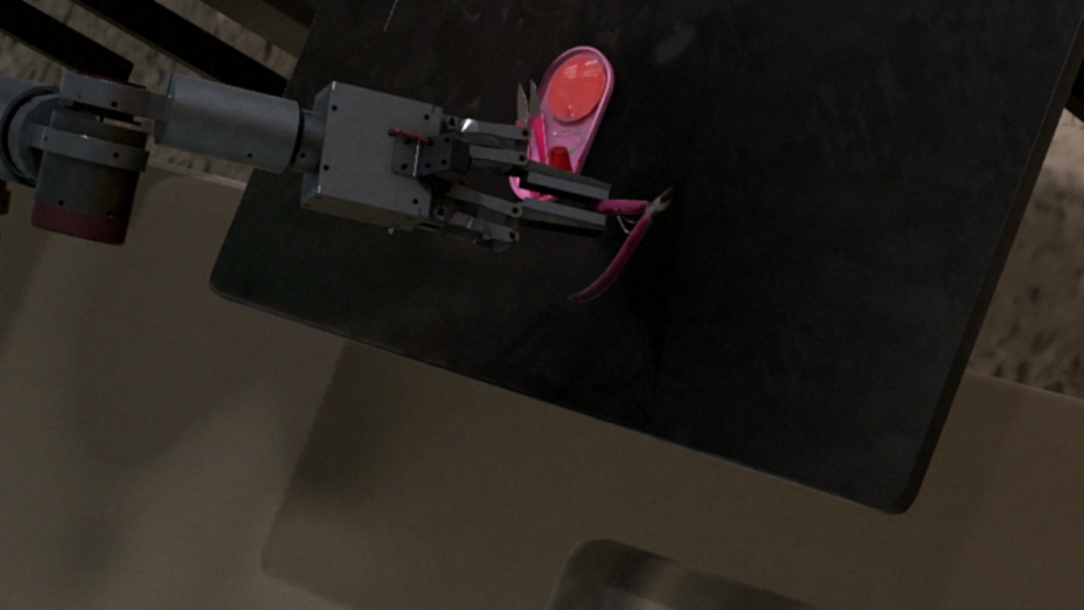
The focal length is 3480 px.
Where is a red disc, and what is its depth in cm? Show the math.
Pixel: (584, 95)
Endpoints: (563, 122), (589, 56)
Size in pixels = √((589 - 563)² + (122 - 56)²) = 71 px
Actual size ≈ 5.4 cm
Depth = focal length · actual size / size in pixels = 3480 · 5.4 / 71 = 264.7 cm
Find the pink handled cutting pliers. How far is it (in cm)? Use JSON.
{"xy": [603, 285], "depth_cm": 243.2}
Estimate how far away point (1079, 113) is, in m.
2.527
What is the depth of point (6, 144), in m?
2.403
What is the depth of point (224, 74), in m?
3.722
